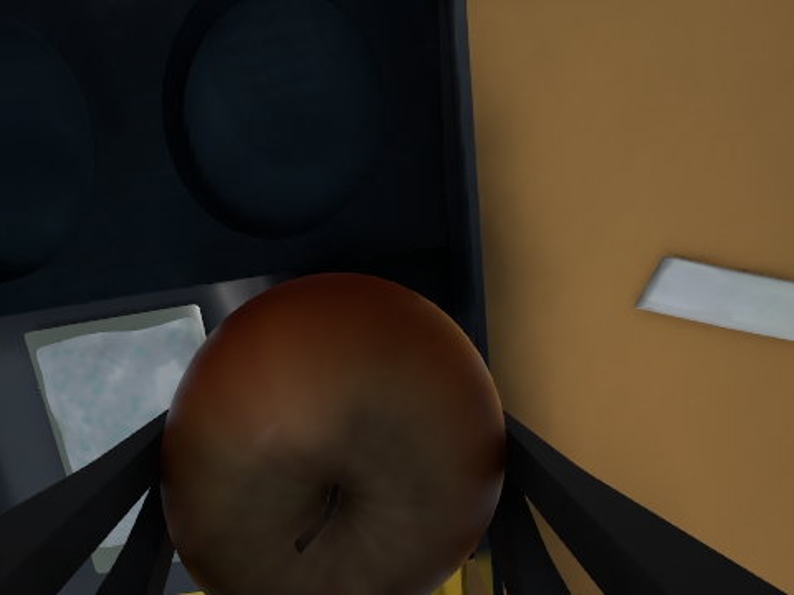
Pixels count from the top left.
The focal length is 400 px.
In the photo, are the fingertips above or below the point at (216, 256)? below
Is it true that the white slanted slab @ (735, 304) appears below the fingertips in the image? no
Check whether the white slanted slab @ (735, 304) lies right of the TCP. yes
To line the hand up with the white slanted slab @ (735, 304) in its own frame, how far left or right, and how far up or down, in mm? 204 to the right, then 24 down
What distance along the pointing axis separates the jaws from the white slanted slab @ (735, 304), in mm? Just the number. 99
